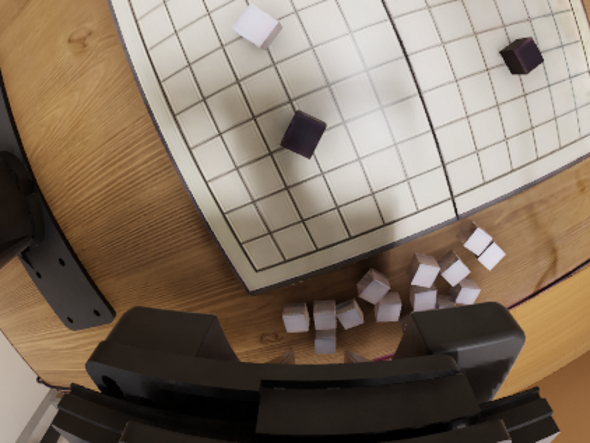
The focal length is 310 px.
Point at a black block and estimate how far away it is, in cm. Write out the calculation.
Location: (306, 140)
Opposite edges: (294, 152), (312, 116)
Span in pixels = sqrt((312 - 294)**2 + (152 - 116)**2) = 40 px
Physical span ~ 1.3 cm
Depth = focal length * physical span / span in pixels = 310 * 1.3 / 40 = 10.1 cm
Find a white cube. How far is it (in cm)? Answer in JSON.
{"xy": [260, 37], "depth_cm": 8.5}
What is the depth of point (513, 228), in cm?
13.6
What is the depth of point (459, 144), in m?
0.106
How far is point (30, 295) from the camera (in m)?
0.156
